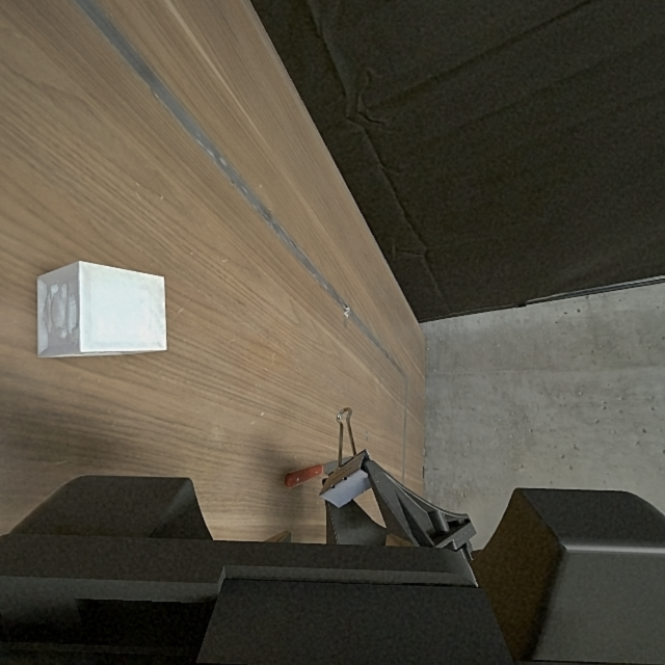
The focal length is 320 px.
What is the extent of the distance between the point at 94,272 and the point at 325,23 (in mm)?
492

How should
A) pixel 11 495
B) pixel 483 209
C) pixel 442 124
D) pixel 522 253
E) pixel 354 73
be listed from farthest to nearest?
pixel 522 253, pixel 483 209, pixel 442 124, pixel 354 73, pixel 11 495

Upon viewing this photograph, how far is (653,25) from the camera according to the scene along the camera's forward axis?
424 millimetres

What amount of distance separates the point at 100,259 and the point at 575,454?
3.683 ft

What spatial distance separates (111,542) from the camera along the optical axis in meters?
0.038

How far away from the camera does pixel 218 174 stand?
1.174ft

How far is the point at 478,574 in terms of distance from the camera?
0.061 m

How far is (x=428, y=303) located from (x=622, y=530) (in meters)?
1.119

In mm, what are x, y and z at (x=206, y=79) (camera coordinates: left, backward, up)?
(139, -355, 279)

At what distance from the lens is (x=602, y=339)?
0.975 meters

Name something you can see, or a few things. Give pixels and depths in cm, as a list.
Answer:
- binder clip (349, 478): 27.9 cm
- white cube (94, 301): 18.9 cm

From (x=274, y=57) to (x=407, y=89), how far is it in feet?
0.686

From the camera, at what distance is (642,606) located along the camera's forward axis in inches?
1.68

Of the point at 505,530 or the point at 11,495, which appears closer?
the point at 505,530

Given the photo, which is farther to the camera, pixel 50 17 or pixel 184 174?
pixel 184 174

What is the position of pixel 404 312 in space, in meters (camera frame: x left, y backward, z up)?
(-0.225, -1.002, 0.063)

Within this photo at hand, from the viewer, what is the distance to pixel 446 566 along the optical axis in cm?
3.6

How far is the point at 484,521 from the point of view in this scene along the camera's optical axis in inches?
35.42
